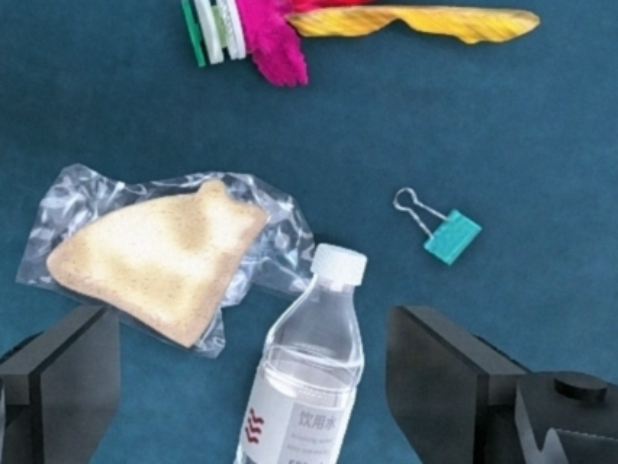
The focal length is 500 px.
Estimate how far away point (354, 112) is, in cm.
32.6
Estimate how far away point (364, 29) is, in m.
0.291
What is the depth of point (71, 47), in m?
0.317
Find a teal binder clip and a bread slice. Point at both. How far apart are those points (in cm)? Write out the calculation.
Teal binder clip: pixel (446, 242), depth ≈ 33.0 cm
Bread slice: pixel (180, 245), depth ≈ 31.3 cm
Offset across the image ≈ 17.4 cm
Depth offset = 33.0 − 31.3 = 1.7 cm
Total distance = √(offset across the image² + depth offset²) = √(17.4² + 1.7²) = 17.5 cm
